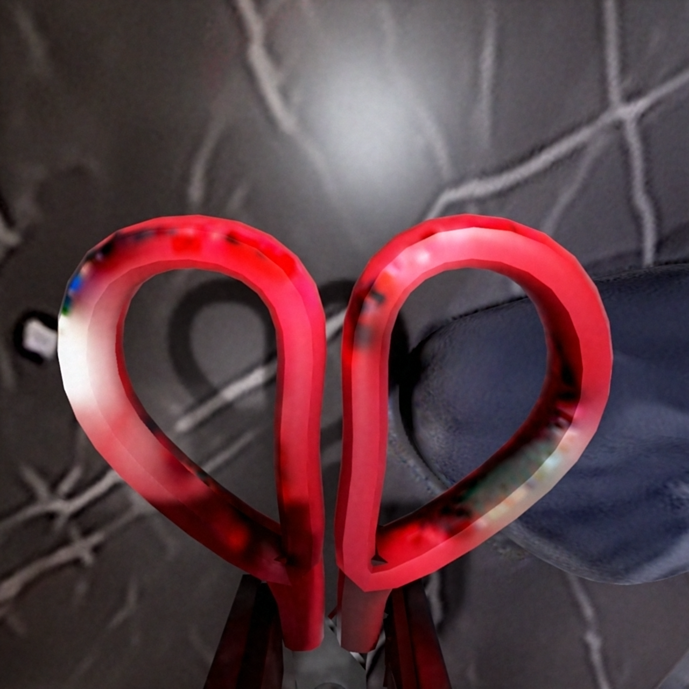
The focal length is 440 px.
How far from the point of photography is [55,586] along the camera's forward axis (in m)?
0.154

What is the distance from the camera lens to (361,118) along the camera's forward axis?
123 mm

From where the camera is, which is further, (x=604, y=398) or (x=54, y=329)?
(x=54, y=329)

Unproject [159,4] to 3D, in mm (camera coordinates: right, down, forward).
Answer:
(-47, -87, 113)

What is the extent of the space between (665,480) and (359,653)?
0.093 meters

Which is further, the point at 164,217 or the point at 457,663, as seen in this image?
the point at 457,663

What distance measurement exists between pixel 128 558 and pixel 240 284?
0.104m

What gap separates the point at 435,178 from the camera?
0.128 m

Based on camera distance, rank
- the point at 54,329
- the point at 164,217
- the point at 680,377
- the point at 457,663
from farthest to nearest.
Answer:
the point at 457,663 → the point at 54,329 → the point at 680,377 → the point at 164,217

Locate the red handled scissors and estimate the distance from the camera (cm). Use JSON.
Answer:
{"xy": [338, 654], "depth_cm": 7.4}

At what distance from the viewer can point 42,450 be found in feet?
0.463

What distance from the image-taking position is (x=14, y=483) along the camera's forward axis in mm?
143

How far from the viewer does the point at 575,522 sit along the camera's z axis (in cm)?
12.7

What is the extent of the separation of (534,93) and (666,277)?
0.063m

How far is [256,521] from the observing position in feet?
0.224

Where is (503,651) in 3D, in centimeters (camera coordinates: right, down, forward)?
(6.3, 12.2, 17.6)

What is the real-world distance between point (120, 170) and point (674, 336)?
153mm

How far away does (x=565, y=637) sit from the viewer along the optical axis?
177mm
